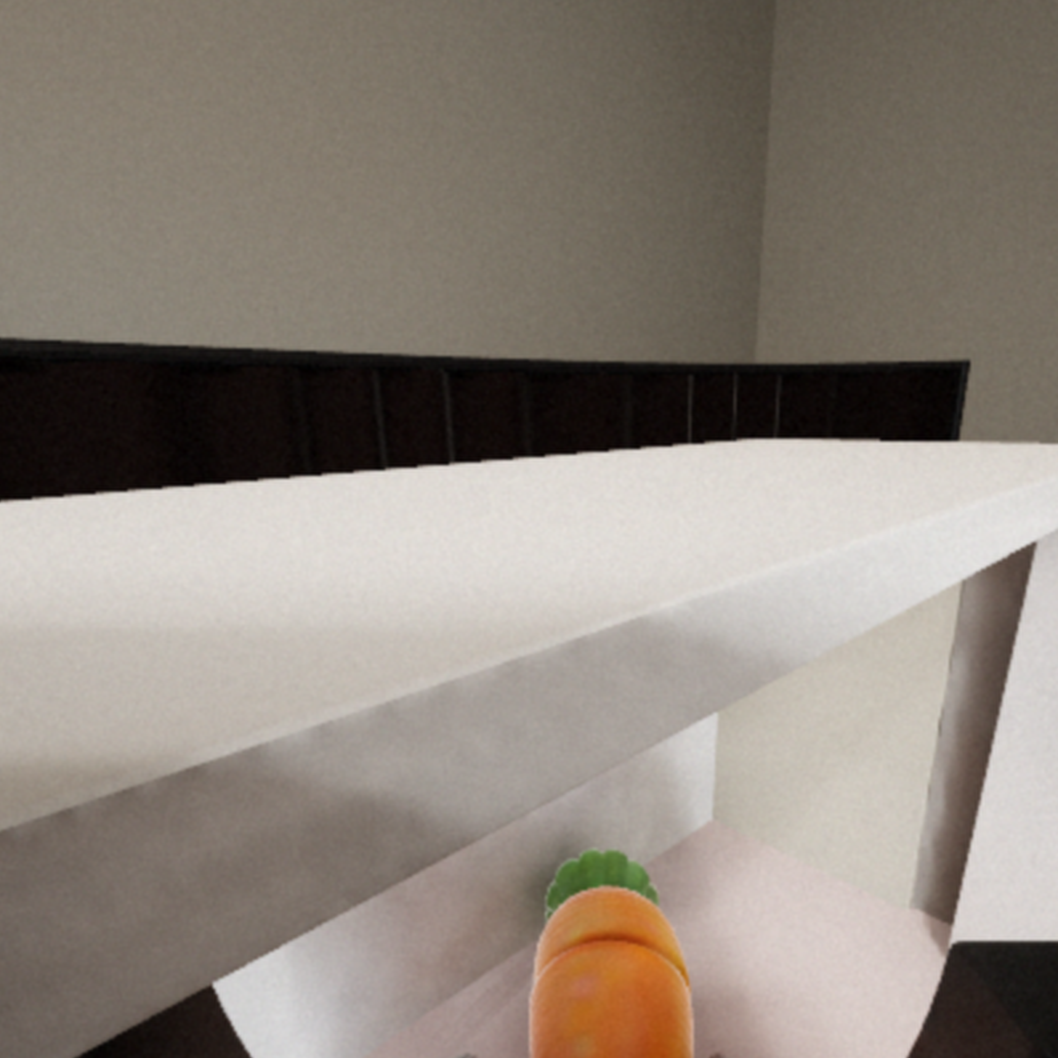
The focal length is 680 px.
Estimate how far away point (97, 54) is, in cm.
101.8
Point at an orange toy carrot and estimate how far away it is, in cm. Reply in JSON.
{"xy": [626, 1014], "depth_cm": 13.3}
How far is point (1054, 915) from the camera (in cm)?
15.6
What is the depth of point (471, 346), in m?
1.571
